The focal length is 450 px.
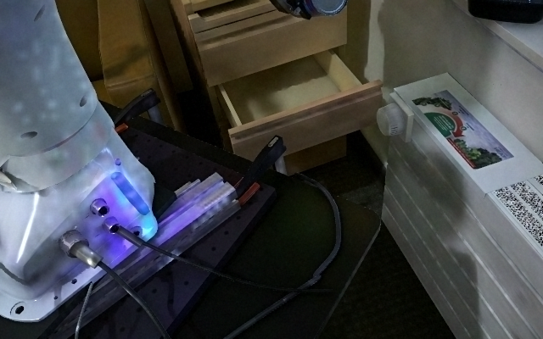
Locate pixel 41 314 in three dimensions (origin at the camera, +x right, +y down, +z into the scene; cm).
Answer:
(-22.5, 14.2, 44.3)

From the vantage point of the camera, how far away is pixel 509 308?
0.757 m

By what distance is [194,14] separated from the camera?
1.017m

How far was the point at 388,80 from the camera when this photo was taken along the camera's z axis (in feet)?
4.035

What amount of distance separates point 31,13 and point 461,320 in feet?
3.099

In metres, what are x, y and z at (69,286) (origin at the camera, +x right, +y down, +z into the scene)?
(-0.204, 0.119, 0.460)

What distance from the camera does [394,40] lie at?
3.689 ft

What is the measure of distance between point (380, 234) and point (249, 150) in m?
0.563

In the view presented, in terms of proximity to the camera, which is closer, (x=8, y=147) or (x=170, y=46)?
(x=8, y=147)

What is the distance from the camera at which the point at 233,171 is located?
0.613 metres

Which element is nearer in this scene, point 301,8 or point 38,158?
point 38,158

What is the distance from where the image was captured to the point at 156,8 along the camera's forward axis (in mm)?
1551

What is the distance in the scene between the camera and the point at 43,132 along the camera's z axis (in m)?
0.395

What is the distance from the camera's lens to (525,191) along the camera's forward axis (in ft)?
2.360

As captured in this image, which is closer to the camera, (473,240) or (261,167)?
(261,167)

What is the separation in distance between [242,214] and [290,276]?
0.099 m

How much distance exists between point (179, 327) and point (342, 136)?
3.452ft
